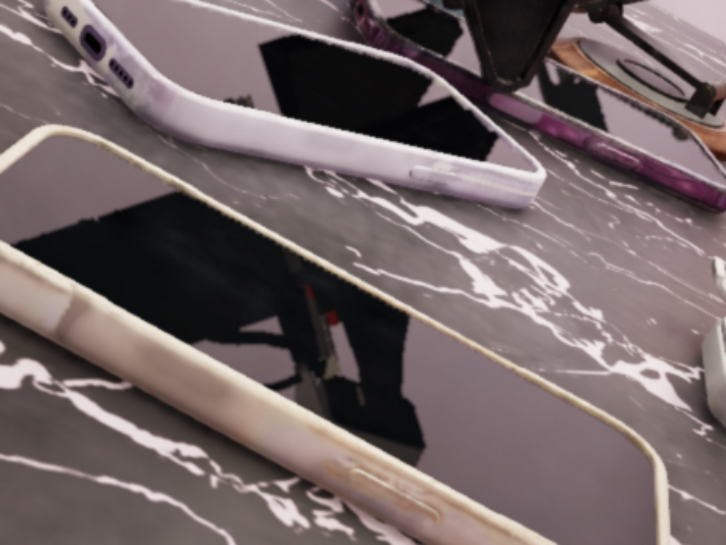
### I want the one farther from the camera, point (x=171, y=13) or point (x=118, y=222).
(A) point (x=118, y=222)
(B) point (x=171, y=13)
B

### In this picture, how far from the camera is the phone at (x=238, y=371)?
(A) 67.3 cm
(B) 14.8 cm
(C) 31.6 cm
C

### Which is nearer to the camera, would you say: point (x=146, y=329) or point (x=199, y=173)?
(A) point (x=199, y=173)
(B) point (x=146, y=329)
B

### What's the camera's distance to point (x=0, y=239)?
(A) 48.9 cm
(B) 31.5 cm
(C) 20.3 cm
B

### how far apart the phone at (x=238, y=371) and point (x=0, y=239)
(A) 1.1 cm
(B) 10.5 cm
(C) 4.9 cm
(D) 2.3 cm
C

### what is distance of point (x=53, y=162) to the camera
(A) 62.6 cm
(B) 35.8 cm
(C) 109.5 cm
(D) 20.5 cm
B

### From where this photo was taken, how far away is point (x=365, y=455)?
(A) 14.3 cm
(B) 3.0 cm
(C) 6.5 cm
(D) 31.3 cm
D

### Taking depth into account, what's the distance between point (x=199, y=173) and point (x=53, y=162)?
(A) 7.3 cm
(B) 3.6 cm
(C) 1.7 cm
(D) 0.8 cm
A

